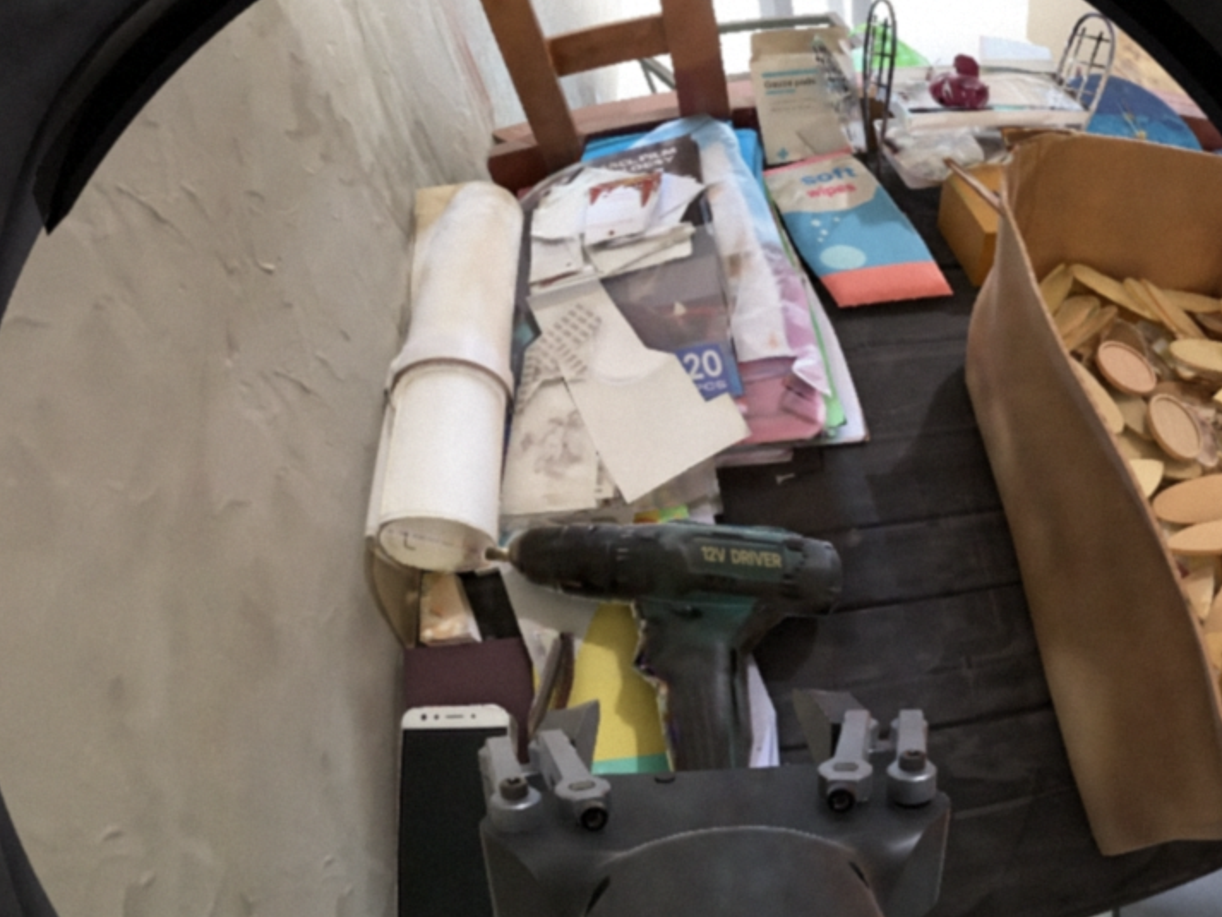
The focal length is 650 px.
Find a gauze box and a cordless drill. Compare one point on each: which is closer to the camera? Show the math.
Gauze box: pixel (809, 112), depth ~ 54.0 cm
Cordless drill: pixel (724, 590), depth ~ 34.9 cm
Comparison: 34.9 < 54.0
Closer to the camera: cordless drill
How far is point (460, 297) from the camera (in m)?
0.44
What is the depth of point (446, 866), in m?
0.32
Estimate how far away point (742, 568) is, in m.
0.35
